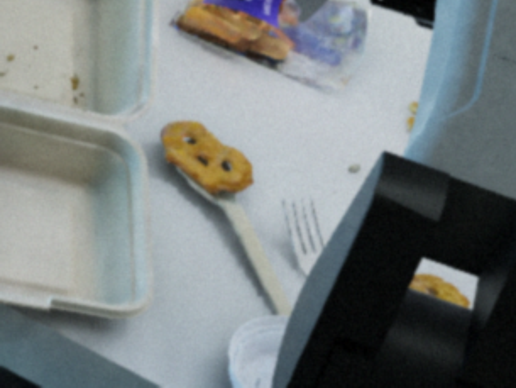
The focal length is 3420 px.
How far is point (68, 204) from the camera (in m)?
1.90
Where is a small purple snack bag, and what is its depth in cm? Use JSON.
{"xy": [247, 12], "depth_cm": 208.4}
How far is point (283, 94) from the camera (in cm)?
209.1
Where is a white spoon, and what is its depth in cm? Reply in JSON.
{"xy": [244, 224], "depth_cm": 194.7}
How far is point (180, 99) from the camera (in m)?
2.04
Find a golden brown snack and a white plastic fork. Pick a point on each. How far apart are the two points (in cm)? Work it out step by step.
Golden brown snack: at (234, 158), depth ≈ 198.7 cm
White plastic fork: at (305, 261), depth ≈ 195.3 cm
Difference across the image ≈ 7.3 cm
Depth difference = 198.7 − 195.3 = 3.4 cm
Total distance = √(difference across the image² + depth difference²) = √(7.3² + 3.4²) = 8.1 cm
